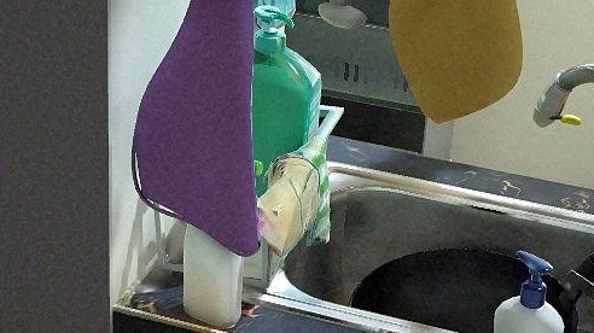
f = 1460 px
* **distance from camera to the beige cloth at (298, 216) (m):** 1.77
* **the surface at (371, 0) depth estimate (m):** 3.44
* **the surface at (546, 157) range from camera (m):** 3.53
